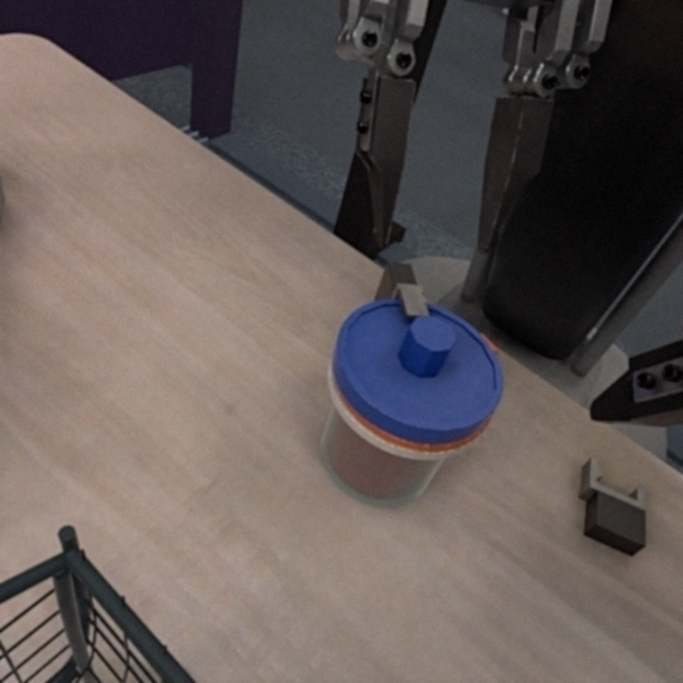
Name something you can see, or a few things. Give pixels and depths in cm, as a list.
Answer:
- ring (407, 445): 23.0 cm
- jar (353, 471): 26.5 cm
- blue lid (440, 351): 23.1 cm
- wire mesh basket (75, 617): 13.8 cm
- clip (626, 532): 28.3 cm

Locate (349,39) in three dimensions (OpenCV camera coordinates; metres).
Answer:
(0.002, -0.099, 0.199)

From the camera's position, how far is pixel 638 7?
1.446 ft

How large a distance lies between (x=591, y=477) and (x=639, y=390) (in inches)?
5.22

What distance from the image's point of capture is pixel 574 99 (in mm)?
506

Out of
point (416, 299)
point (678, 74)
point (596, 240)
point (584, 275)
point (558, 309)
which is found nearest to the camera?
point (416, 299)

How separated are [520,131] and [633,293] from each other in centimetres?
50.3

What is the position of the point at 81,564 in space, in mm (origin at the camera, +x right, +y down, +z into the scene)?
(-52, 44, 121)

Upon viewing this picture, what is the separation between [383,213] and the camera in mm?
225

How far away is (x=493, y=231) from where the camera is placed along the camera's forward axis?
0.791ft

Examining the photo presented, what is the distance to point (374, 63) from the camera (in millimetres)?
207

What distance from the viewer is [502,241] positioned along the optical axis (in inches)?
27.14

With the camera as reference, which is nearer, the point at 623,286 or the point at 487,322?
the point at 623,286

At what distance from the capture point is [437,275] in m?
1.04

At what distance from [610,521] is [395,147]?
20.0 cm

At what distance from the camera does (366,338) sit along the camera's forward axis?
0.819 ft

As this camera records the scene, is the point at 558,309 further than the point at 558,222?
Yes

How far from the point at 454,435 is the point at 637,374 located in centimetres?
6.8
